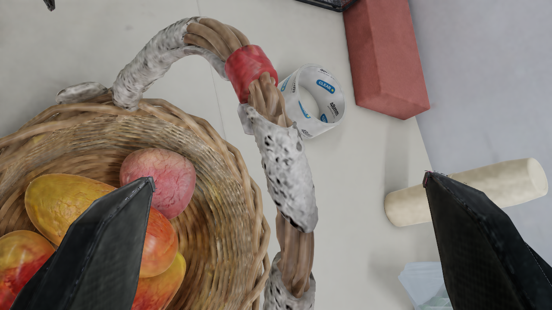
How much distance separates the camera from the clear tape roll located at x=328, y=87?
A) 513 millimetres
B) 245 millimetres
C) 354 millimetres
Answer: A
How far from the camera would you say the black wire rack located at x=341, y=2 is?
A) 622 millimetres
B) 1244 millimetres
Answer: A
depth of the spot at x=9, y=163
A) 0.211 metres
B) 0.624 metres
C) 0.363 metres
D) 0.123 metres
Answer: A
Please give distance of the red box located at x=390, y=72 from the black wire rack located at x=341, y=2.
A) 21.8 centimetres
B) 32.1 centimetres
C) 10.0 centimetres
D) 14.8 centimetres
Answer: D
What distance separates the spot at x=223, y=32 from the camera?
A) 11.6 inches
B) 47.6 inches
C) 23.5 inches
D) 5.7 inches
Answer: D
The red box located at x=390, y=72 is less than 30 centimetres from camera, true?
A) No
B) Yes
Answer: A
